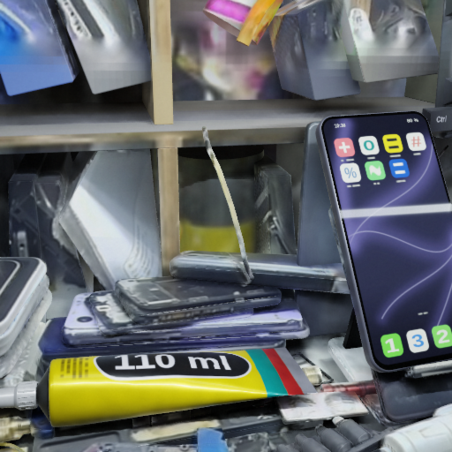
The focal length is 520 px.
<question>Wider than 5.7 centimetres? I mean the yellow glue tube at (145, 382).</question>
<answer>no</answer>
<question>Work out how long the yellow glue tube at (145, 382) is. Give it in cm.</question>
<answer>14.9 centimetres</answer>
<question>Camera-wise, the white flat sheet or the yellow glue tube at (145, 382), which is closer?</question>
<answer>the yellow glue tube</answer>
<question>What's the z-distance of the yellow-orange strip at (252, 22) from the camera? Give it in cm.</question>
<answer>36.2 centimetres</answer>
